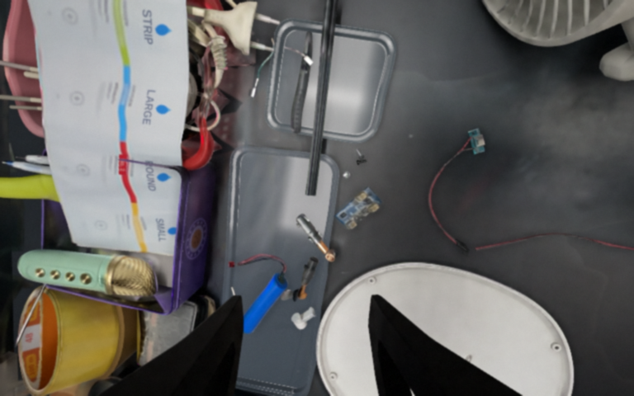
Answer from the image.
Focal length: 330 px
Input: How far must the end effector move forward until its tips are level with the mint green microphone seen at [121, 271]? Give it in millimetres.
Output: It's 153 millimetres.
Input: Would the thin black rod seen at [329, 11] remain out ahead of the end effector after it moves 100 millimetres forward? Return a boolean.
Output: true
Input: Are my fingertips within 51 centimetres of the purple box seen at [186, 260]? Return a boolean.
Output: true
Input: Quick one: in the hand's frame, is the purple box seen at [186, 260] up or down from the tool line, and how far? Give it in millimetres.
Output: It's 83 millimetres down in the gripper's frame.
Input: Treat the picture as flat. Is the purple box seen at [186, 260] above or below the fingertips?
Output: The purple box seen at [186, 260] appears above the fingertips in the picture.
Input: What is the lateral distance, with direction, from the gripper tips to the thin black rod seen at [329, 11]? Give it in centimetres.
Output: 2.0 centimetres to the right or so.
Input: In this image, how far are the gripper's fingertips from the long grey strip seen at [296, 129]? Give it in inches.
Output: Approximately 7.3 inches.
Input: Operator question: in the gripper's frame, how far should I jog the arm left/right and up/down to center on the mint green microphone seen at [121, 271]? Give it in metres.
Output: Shift 0.163 metres to the left and 0.091 metres down.
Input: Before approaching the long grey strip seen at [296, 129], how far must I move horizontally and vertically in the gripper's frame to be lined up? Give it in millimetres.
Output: The sideways and vertical offset from the gripper's axis to the long grey strip seen at [296, 129] is 7 millimetres to the left and 25 millimetres up.
